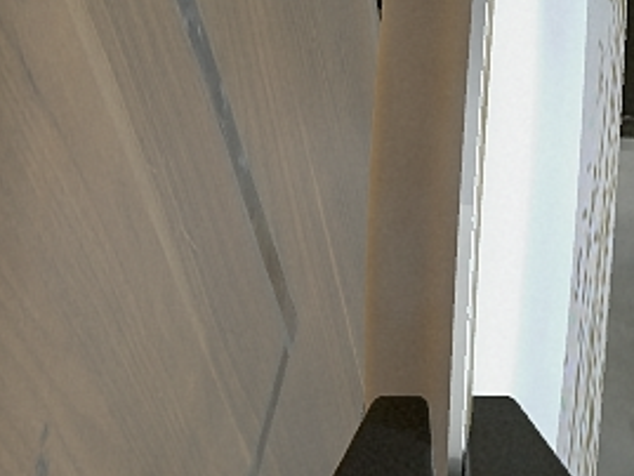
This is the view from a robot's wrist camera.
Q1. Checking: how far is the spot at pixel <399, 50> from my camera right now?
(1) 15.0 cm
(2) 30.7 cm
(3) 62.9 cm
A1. (1) 15.0 cm

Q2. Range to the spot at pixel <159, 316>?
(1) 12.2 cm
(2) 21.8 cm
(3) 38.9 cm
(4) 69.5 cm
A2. (4) 69.5 cm

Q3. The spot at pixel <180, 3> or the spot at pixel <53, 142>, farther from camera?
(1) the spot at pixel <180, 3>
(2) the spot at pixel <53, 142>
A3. (1) the spot at pixel <180, 3>

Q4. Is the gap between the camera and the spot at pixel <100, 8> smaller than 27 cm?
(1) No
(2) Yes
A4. (1) No

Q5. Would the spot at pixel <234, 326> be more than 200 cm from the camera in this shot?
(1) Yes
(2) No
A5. (2) No

